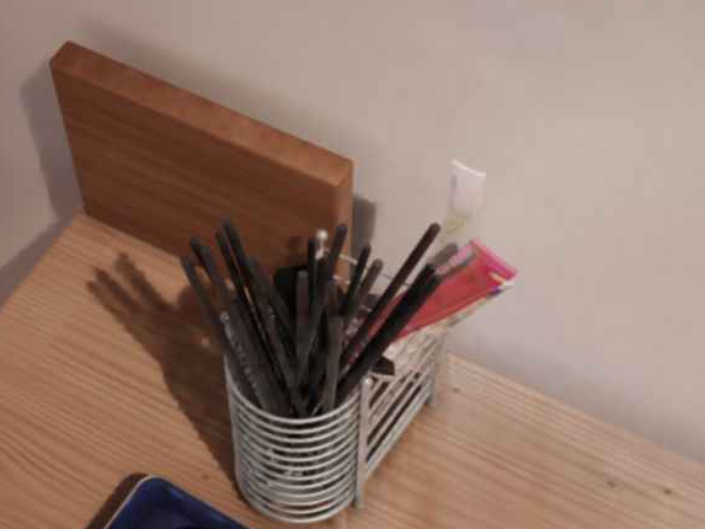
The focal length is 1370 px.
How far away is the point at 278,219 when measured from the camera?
847 millimetres

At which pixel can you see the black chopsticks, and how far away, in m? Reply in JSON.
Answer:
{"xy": [299, 389], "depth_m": 0.779}

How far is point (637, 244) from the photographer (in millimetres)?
771

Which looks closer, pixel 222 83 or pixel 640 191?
pixel 640 191

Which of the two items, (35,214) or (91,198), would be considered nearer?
(91,198)

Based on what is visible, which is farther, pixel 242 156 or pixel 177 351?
pixel 177 351

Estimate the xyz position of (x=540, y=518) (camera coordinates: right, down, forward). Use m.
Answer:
(0.118, 0.159, 0.852)

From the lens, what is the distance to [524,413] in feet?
2.927

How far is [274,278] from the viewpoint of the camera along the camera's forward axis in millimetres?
707

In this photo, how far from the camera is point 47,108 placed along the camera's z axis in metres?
0.972

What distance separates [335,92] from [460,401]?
22.9 centimetres

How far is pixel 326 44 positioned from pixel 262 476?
25.0 cm

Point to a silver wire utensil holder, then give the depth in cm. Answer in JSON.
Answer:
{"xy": [353, 468], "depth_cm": 80.8}

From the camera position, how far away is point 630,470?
2.860 feet

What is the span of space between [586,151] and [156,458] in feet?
1.112

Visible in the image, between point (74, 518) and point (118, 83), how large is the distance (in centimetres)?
26.9

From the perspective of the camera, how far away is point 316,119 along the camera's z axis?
2.713 feet

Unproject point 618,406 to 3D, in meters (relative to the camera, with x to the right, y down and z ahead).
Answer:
(0.178, 0.095, 0.914)

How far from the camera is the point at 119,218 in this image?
947 mm
